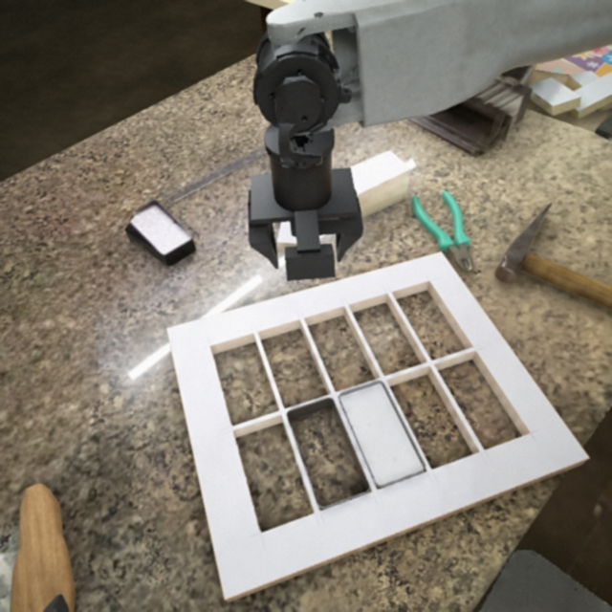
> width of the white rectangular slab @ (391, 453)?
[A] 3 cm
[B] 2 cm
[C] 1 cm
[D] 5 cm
[D]
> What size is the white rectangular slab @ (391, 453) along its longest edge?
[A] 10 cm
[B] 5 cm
[A]
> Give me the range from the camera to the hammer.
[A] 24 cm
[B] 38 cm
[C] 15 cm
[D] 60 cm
[D]
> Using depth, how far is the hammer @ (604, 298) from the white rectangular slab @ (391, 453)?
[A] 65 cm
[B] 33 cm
[B]
